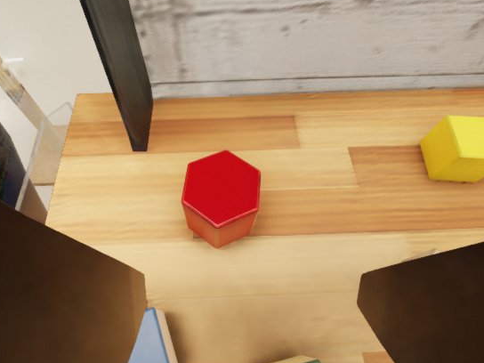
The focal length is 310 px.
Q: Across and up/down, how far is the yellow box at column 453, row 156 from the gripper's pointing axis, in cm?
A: right 12.4 centimeters and up 1.9 centimeters
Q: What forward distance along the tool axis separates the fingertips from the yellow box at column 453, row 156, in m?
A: about 0.089 meters
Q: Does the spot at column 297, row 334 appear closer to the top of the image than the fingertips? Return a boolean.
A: false
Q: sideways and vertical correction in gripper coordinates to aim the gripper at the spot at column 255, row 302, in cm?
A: right 1.0 centimeters and down 5.1 centimeters
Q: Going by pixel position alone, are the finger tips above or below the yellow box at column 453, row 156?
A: below
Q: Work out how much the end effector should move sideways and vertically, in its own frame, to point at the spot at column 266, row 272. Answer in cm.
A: right 1.7 centimeters and down 4.0 centimeters
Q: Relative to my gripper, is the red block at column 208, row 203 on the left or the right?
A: left
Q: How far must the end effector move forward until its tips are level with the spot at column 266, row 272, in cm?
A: about 6.5 centimeters
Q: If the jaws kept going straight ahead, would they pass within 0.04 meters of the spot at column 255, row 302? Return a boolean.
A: false
